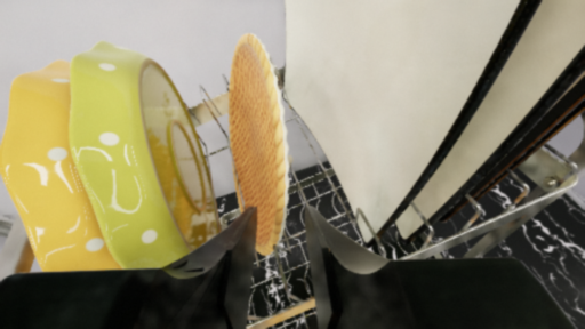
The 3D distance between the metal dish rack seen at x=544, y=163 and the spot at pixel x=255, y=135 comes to 22.6 centimeters.
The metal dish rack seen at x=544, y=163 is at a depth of 17.1 centimeters.
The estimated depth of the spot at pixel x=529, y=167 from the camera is 18.3 centimeters.
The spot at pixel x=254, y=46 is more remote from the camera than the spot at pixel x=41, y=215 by 4.4 centimeters.
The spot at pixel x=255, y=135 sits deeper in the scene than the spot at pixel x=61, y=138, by 11.7 centimeters.
